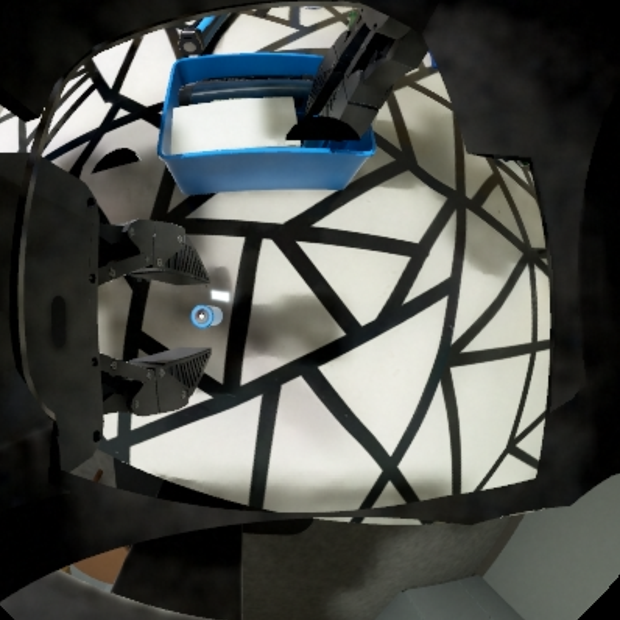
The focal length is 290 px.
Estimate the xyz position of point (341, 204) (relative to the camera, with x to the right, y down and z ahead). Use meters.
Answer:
(0.036, -0.116, 0.304)

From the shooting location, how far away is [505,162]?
36.2 cm

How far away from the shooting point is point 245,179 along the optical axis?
25.4cm

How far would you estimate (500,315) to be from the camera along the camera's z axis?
0.35 meters

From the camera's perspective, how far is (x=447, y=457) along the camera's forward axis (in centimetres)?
33.0

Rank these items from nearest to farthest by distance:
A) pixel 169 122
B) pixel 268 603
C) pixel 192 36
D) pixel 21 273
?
pixel 21 273
pixel 169 122
pixel 192 36
pixel 268 603

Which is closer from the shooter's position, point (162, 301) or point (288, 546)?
point (162, 301)

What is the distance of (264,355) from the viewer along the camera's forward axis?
28.6 cm

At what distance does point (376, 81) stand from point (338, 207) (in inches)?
6.74

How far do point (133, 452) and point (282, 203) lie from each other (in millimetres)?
325

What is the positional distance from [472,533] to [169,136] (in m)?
2.12

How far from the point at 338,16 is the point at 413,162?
327mm

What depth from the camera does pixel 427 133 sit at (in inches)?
13.04

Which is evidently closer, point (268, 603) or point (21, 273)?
point (21, 273)

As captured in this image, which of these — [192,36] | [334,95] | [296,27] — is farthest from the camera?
[296,27]

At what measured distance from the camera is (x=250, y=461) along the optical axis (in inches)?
11.08

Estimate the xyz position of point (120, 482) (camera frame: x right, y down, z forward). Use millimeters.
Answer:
(-510, 474, 570)

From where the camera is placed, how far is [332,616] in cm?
101.7

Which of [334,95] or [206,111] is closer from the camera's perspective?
[334,95]

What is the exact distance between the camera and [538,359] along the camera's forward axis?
0.37m

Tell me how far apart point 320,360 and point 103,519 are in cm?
29.0

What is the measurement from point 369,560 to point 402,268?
59.53 inches

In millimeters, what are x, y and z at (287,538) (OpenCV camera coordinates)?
(-84, 989, 978)
